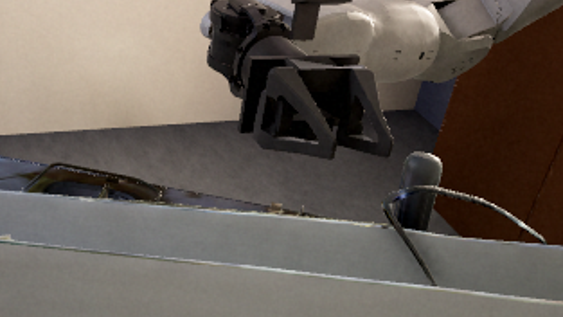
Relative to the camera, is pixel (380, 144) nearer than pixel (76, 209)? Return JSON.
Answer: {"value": false}
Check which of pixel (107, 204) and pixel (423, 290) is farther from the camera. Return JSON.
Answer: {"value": "pixel (107, 204)"}
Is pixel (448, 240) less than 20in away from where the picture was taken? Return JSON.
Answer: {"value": true}
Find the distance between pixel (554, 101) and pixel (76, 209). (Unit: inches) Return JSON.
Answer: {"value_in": 82.0}
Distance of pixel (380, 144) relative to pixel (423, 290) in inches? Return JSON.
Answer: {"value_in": 10.0}
